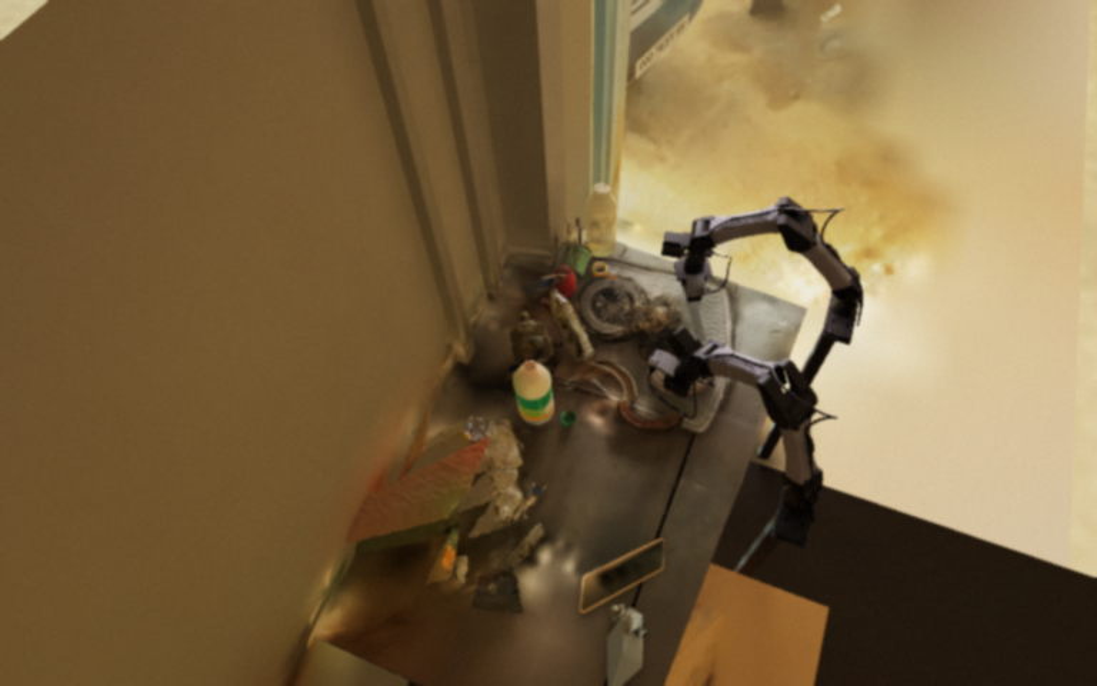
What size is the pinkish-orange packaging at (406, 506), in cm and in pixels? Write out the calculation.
Real size ≈ 34.9 cm
Opposite edges: (347, 536), (475, 472)
Size in pixels = √((475 − 347)² + (536 − 472)²) = 143 px
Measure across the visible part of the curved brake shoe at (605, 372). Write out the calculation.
Real size ≈ 16.9 cm
Opposite edges: (587, 360), (636, 393)
Size in pixels = √((636 − 587)² + (393 − 360)²) = 59 px
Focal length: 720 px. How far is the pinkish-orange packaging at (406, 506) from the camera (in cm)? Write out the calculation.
Distance = focal length × real size ÷ size in pixels = 720 × 34.9 ÷ 143 = 175.7 cm
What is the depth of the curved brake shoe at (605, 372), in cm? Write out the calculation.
Distance = focal length × real size ÷ size in pixels = 720 × 16.9 ÷ 59 = 206.2 cm
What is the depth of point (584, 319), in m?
2.104
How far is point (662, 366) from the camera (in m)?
1.875
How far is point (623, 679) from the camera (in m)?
1.615
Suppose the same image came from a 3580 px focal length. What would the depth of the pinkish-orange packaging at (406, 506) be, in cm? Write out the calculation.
Distance = focal length × real size ÷ size in pixels = 3580 × 34.9 ÷ 143 = 873.7 cm
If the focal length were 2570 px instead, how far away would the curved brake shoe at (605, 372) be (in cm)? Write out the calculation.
Distance = focal length × real size ÷ size in pixels = 2570 × 16.9 ÷ 59 = 736.2 cm
